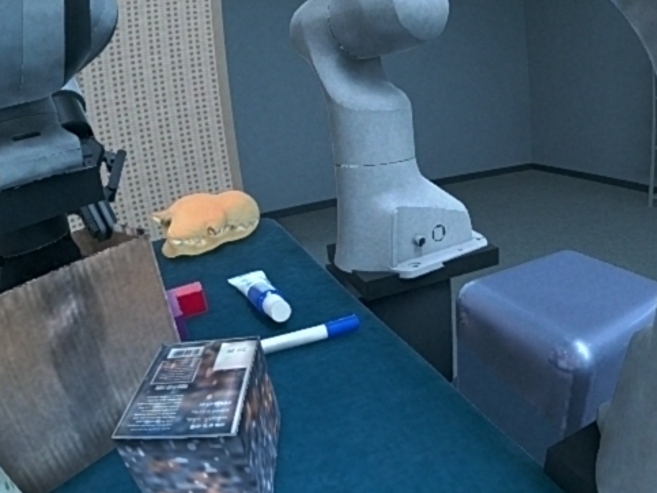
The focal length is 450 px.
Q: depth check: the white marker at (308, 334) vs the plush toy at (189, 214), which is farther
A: The plush toy, by depth.
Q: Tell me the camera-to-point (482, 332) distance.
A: Close to 18 inches.
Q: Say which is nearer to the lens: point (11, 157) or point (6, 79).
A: Point (6, 79) is the nearer one.
